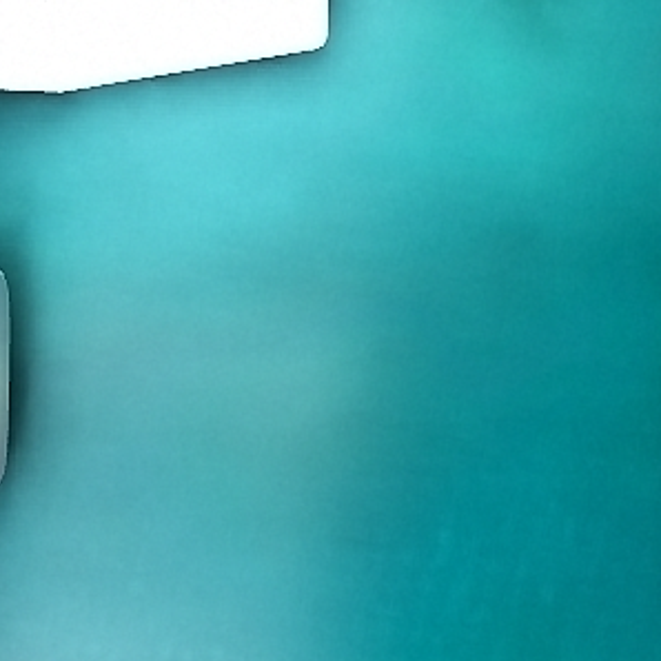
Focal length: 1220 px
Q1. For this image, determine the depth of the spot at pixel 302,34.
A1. Roughly 198mm.

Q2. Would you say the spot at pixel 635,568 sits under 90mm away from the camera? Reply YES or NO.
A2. NO

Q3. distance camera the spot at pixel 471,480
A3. I'd say 204mm.

